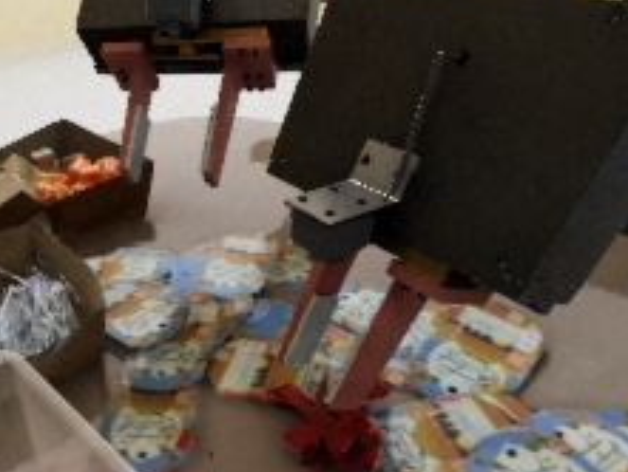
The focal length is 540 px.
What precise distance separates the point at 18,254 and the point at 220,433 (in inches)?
9.71

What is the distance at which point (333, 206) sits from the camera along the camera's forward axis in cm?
22.4

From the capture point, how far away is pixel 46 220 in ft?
1.566

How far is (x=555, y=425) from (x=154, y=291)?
0.903 ft

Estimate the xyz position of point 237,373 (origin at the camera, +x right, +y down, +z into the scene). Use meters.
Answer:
(-0.052, 0.092, 0.345)

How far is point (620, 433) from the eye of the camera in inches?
12.75

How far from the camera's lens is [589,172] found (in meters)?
0.192

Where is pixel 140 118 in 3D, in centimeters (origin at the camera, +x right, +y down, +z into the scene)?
(-10.6, -6.8, 32.4)

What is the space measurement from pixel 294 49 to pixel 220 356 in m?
0.193

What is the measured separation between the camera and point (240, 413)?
1.045 feet

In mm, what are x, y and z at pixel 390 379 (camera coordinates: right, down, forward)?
(44, 93, 353)

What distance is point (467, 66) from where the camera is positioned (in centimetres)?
22.4

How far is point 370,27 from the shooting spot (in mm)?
256

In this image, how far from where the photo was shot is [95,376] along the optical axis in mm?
335

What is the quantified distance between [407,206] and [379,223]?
1.3cm

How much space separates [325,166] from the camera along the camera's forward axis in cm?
26.2

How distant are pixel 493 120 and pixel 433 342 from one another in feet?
0.646
